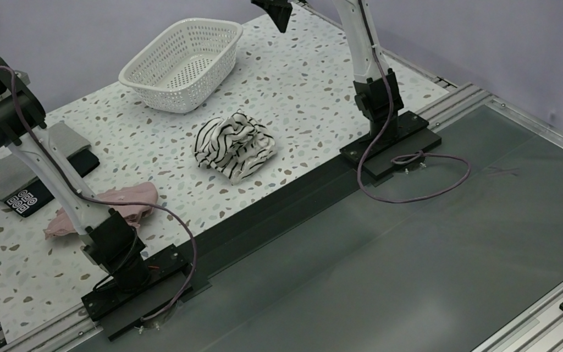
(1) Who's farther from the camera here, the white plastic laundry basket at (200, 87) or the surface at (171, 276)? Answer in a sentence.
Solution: I'd go with the white plastic laundry basket at (200, 87).
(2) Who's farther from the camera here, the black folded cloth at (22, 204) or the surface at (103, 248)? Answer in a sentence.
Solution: I'd go with the black folded cloth at (22, 204).
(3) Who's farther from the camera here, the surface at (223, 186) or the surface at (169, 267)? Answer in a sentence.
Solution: I'd go with the surface at (223, 186).
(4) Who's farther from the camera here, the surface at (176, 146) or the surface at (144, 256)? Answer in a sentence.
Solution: I'd go with the surface at (176, 146).
